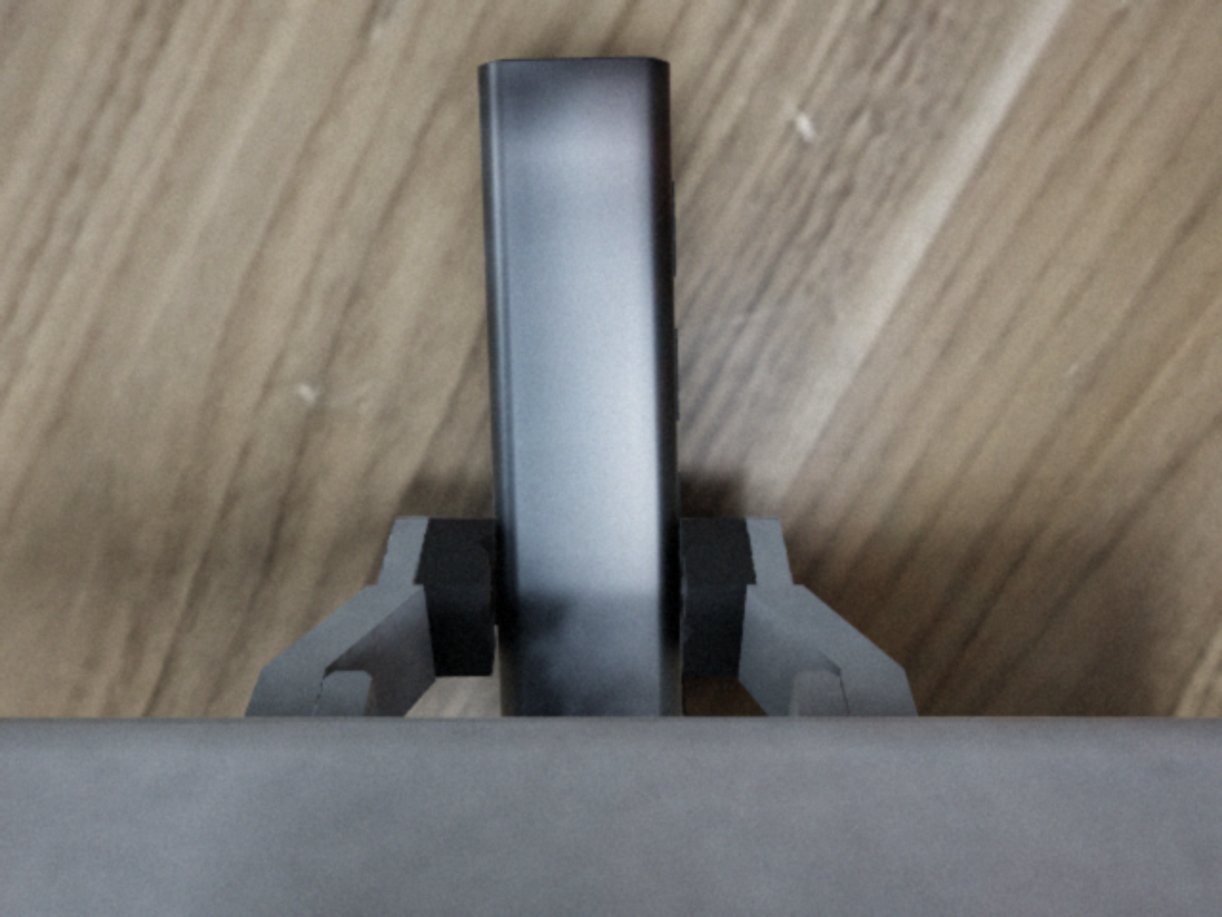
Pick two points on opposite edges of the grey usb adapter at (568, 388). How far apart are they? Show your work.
Actual size ~ 2.7 cm
Edges: (489, 391), (677, 384)
Apparent size = sqrt((677 - 489)**2 + (391 - 384)**2) = 188 px
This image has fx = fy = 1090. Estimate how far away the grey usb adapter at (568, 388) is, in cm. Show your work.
Depth = focal length * actual size / apparent size = 1090 * 2.7 / 188 = 15.7 cm
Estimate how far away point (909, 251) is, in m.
0.181
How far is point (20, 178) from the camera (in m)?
0.178
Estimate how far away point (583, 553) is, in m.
0.159
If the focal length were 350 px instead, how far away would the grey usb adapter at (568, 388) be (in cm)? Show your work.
Depth = focal length * actual size / apparent size = 350 * 2.7 / 188 = 5.0 cm
